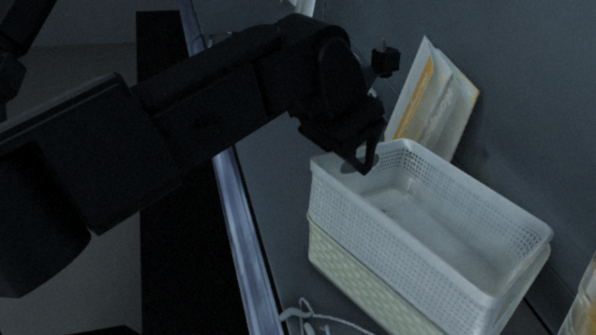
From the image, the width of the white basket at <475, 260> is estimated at 24.8cm.
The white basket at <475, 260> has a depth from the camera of 63.3cm.
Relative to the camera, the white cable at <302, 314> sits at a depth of 60.0cm.
